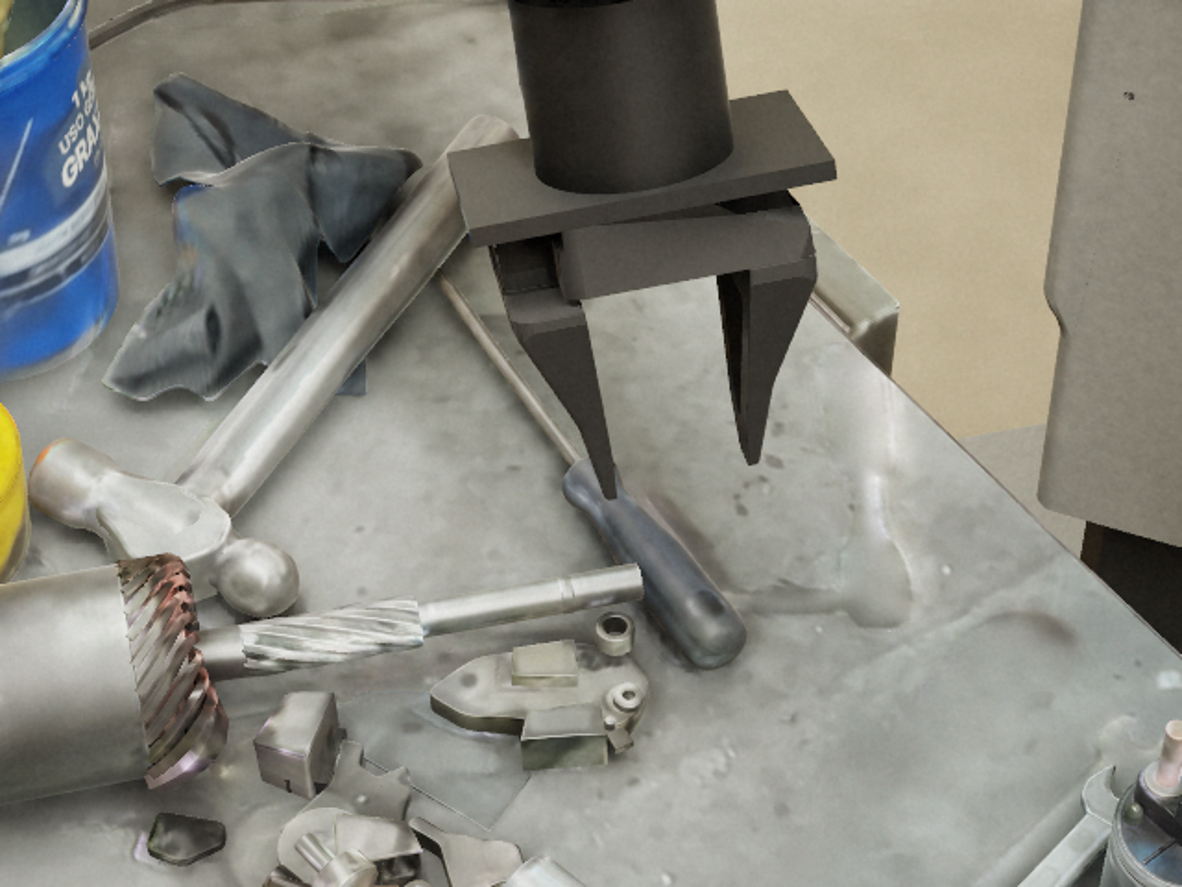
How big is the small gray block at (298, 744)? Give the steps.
True span ≈ 3.4 cm
Endpoints: (281, 788), (319, 692)
Span in pixels = √((319 - 281)² + (788 - 692)²) = 103 px
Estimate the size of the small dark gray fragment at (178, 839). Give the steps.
True span ≈ 2.4 cm
Endpoints: (149, 835), (223, 847)
Span in pixels = √((223 - 149)² + (847 - 835)²) = 75 px
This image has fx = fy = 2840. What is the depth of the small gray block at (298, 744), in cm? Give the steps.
Depth = focal length · true span / span in pixels = 2840 · 3.4 / 103 = 93.7 cm
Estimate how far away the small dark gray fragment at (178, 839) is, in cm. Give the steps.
Depth = focal length · true span / span in pixels = 2840 · 2.4 / 75 = 90.9 cm
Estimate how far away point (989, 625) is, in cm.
98.7
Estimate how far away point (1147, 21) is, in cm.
105.8
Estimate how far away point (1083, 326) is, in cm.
118.2
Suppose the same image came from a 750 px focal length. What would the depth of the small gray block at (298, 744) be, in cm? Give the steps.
Depth = focal length · true span / span in pixels = 750 · 3.4 / 103 = 24.8 cm
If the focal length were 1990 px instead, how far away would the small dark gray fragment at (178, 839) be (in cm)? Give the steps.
Depth = focal length · true span / span in pixels = 1990 · 2.4 / 75 = 63.7 cm
